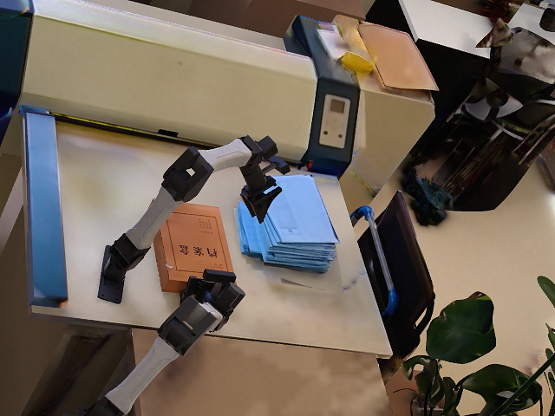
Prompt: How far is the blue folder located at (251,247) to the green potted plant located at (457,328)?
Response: 0.69 metres.

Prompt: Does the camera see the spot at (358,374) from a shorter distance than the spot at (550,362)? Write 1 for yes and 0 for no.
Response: 0

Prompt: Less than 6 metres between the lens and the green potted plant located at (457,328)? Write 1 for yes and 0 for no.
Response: 1

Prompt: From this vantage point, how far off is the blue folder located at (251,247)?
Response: 3.39 metres.

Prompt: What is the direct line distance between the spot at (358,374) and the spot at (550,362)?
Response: 0.67 metres.

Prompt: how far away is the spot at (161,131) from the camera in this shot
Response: 3.60 metres.

